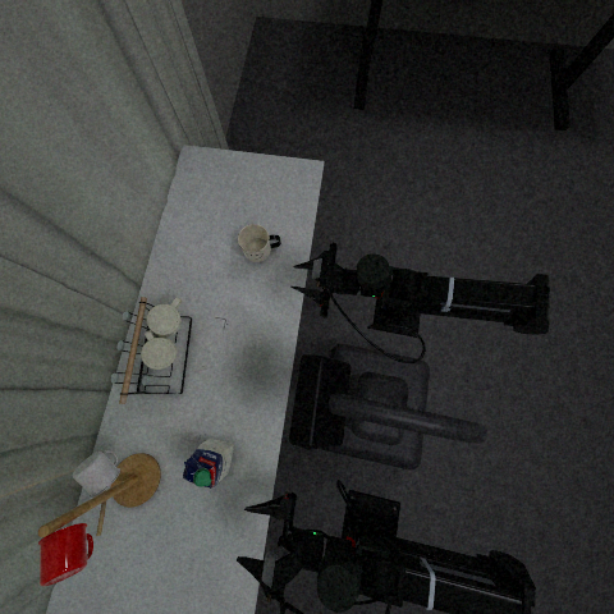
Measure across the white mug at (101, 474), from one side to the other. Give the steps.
Actual size ≈ 8.5 cm
Edges: (87, 458), (110, 484)
Size in the image = √((110 − 87)² + (484 − 458)²) = 35 px
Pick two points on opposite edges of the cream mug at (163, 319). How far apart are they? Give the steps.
Actual size ≈ 8.3 cm
Edges: (163, 304), (163, 336)
Size in the image = 336 − 304 = 32 px
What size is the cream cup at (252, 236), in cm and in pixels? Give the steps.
Actual size ≈ 11.0 cm
Edges: (243, 227), (269, 253)
Size in the image = √((269 − 243)² + (253 − 227)²) = 37 px
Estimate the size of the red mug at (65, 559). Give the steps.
Actual size ≈ 8.6 cm
Edges: (56, 530), (71, 576)
Size in the image = √((71 − 56)² + (576 − 530)²) = 48 px
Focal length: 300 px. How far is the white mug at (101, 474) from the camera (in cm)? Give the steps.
Depth = focal length × actual size / size in the image = 300 × 8.5 / 35 = 72.9 cm
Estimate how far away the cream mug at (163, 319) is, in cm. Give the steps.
Depth = focal length × actual size / size in the image = 300 × 8.3 / 32 = 77.8 cm
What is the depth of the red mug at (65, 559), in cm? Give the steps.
Depth = focal length × actual size / size in the image = 300 × 8.6 / 48 = 53.8 cm
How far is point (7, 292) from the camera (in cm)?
55.8
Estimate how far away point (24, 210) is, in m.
0.570
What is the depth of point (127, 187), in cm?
84.4
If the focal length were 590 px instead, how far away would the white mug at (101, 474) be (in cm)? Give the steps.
Depth = focal length × actual size / size in the image = 590 × 8.5 / 35 = 143.3 cm
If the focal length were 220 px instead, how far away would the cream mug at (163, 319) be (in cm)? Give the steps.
Depth = focal length × actual size / size in the image = 220 × 8.3 / 32 = 57.1 cm
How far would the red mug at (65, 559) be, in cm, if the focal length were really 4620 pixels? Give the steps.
Depth = focal length × actual size / size in the image = 4620 × 8.6 / 48 = 827.8 cm
